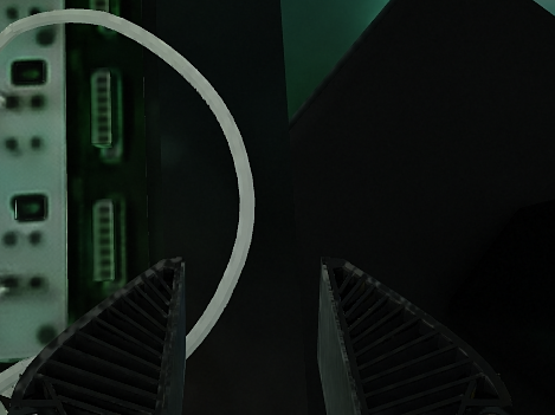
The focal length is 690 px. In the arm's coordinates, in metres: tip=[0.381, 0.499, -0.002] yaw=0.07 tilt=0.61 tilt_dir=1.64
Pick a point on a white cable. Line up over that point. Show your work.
White cable: pixel (221, 116)
Going straight down, the gripper lands at: (243, 295)
Offset right in the image ≈ -0.007 m
Offset up in the image ≈ 0.049 m
Image right, in the arm's axes = (cos(yaw), sin(yaw)) = (cos(0.07), sin(0.07)) = (0.998, 0.070)
Image up, in the arm's axes = (-sin(yaw), cos(yaw)) = (-0.070, 0.998)
Move = offset right × image right + offset up × image up = -0.007 × (0.998, 0.070) + 0.049 × (-0.070, 0.998) = (-0.010, 0.048) m
Target = tip + move = (0.381, 0.499) + (-0.010, 0.048) = (0.371, 0.547) m
Distance to move = √((-0.010)² + 0.048²) = 0.049 m
Lined up before the move (within 0.02 m)? 0.049 ≥ 0.02, so no
